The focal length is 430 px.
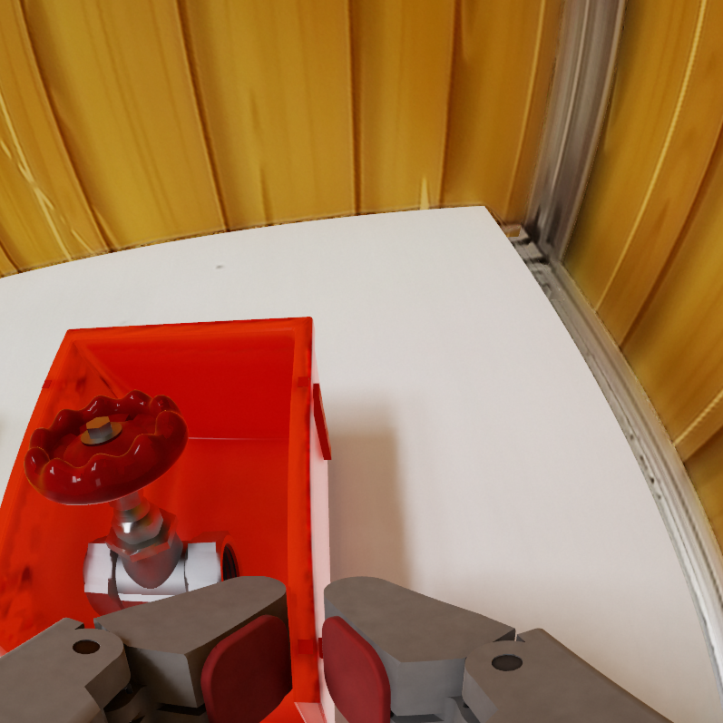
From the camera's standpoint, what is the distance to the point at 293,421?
143mm

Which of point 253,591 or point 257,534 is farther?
point 257,534

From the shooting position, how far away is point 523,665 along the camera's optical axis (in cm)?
6.3

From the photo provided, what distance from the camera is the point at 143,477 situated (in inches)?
4.51

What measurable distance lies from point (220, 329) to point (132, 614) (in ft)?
0.378

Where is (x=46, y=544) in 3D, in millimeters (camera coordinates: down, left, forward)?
(76, 123, 130)

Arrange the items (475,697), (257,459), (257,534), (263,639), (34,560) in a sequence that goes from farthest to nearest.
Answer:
(257,459)
(257,534)
(34,560)
(263,639)
(475,697)

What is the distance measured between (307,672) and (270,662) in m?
0.011

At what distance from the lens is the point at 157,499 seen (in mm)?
201

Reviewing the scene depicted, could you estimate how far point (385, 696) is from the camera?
0.072 m

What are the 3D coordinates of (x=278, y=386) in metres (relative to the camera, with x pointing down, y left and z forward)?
(0.012, 0.038, 0.195)

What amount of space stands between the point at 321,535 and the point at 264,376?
0.074 meters

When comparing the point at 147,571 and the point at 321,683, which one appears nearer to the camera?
the point at 321,683

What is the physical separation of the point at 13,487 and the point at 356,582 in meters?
0.128

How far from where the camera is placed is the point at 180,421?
0.136m

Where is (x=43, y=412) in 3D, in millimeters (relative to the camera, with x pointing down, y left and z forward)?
(23, 128, 141)

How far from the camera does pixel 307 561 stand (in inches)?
4.47

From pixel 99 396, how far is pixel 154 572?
0.237 feet

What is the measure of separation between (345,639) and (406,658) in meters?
0.019

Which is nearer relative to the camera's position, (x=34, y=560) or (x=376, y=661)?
(x=376, y=661)

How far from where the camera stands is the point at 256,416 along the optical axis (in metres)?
0.211

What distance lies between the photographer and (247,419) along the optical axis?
21.2 cm

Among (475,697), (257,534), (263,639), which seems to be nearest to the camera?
(475,697)
